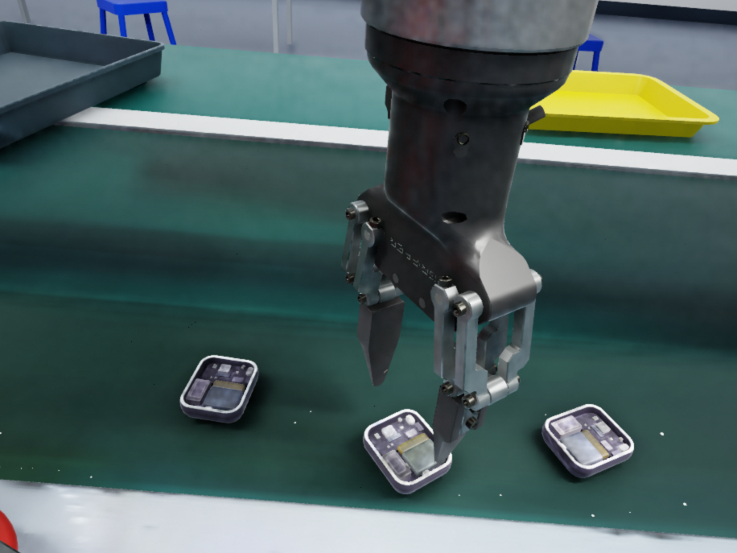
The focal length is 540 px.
depth of the spot at (657, 338) relative to the open watch case at pixel (216, 378), how much more
In centimetres, please. Roughly is fine.
Answer:
approx. 7 centimetres
Looking at this photo, what's the depth of the spot at (397, 273), in centimetres? Roughly is fine.
Answer:
approx. 24 centimetres
What distance separates the spot at (197, 431) from the camera, in centimetres? Roughly is fine.
Answer:
approx. 32 centimetres
